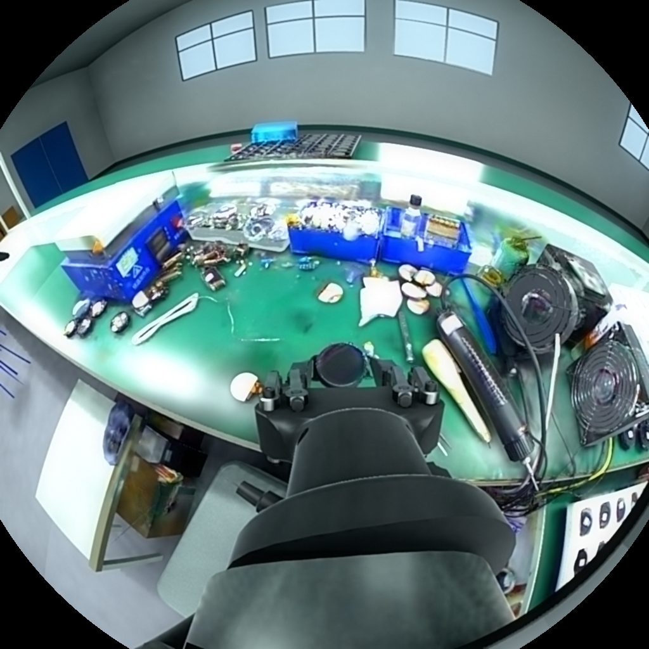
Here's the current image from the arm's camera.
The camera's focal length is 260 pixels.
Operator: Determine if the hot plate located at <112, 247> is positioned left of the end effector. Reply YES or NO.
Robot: YES
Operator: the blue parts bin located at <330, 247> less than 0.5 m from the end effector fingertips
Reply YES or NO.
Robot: YES
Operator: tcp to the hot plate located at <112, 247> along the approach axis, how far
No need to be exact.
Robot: 0.10 m
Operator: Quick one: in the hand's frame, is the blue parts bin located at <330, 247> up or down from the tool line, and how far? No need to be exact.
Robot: 0.13 m up
